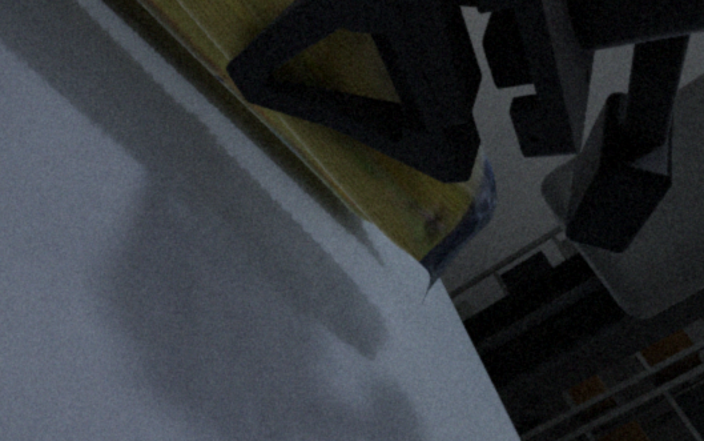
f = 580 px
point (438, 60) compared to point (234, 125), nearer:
point (438, 60)
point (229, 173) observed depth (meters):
0.237
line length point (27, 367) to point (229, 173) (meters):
0.142
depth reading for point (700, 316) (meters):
0.671
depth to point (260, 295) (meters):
0.197
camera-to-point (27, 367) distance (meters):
0.103
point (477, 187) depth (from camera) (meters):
0.242
